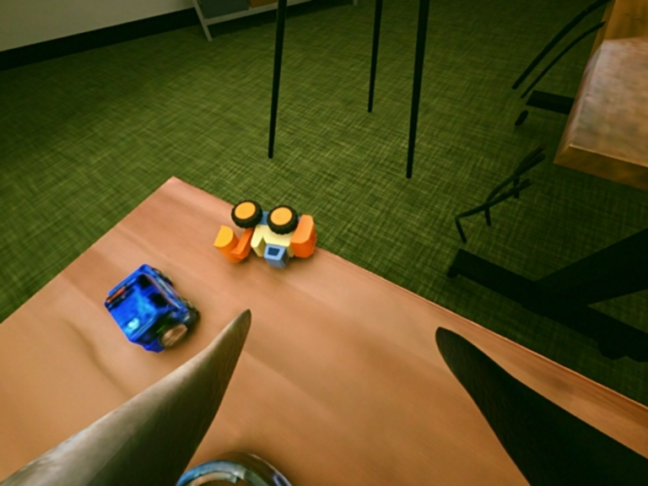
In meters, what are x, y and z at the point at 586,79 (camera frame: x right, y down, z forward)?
(0.253, -0.157, 0.227)

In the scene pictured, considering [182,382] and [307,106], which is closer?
[182,382]

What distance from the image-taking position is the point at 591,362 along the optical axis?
59.6 cm

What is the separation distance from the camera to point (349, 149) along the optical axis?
1.060 metres

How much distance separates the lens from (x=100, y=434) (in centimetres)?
4.6

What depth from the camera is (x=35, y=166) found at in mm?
1173

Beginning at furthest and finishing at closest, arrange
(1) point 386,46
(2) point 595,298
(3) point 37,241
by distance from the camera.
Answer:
(1) point 386,46 > (3) point 37,241 > (2) point 595,298

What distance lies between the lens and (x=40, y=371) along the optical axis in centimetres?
24.3

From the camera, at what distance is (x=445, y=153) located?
1001mm

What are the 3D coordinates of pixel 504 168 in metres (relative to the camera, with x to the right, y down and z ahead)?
(0.717, -0.297, 0.937)

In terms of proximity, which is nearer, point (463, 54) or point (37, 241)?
point (37, 241)

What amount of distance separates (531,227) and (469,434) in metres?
0.867

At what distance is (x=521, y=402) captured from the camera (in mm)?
63

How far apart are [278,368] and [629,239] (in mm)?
590

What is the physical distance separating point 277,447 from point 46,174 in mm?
1680

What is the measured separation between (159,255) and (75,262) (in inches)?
4.48

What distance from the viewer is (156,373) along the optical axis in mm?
234
